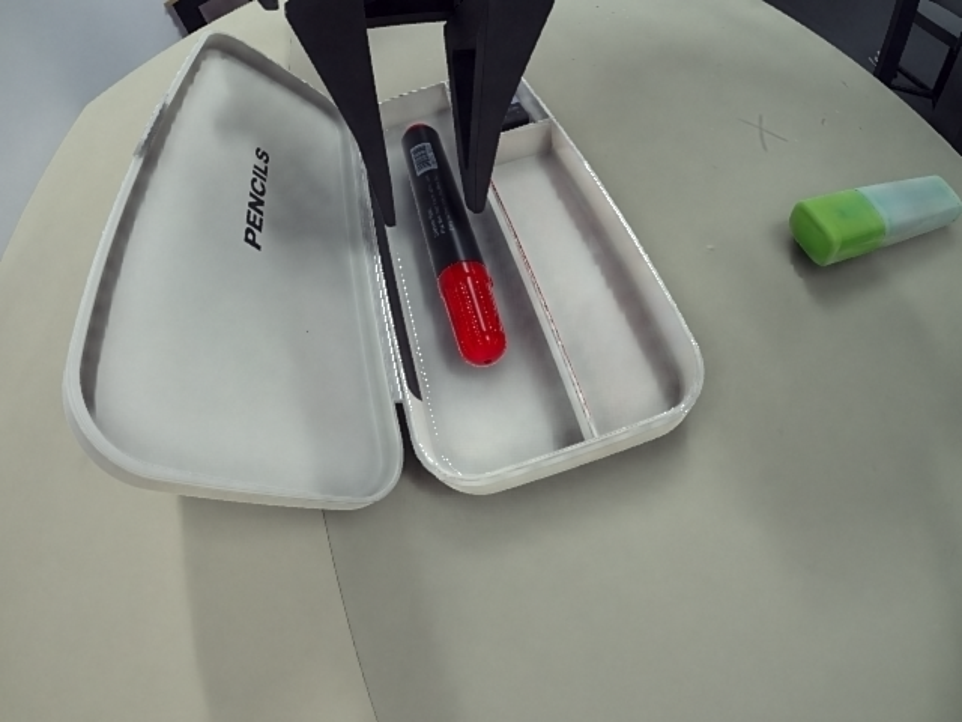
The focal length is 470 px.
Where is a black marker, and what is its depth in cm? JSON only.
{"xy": [438, 199], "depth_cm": 17.1}
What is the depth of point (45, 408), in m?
0.20
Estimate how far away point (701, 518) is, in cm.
12.4
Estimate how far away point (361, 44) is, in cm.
10.1
